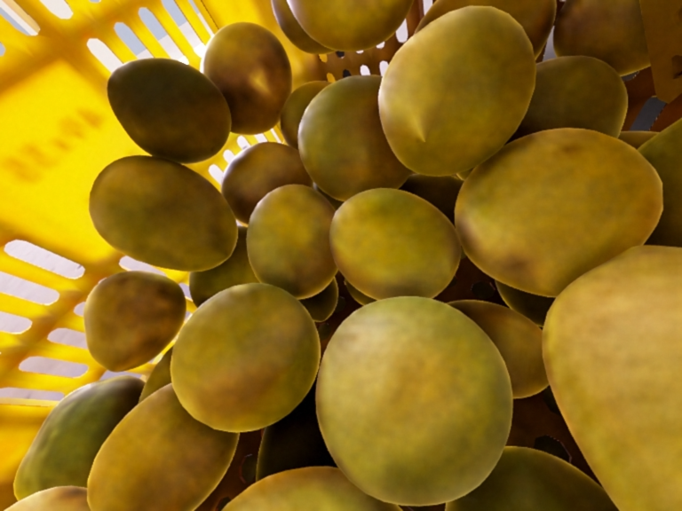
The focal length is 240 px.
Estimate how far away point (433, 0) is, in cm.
12.9
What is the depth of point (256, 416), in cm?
7.2
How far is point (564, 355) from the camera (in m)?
0.050
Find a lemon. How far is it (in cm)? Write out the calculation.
Pixel: (469, 117)
Edges: (415, 34), (501, 147)
Size in the image = sqrt((501 - 415)**2 + (147 - 34)**2) = 142 px
Physical size ~ 3.8 cm
Depth = focal length * physical size / size in the image = 240 * 3.8 / 142 = 6.4 cm
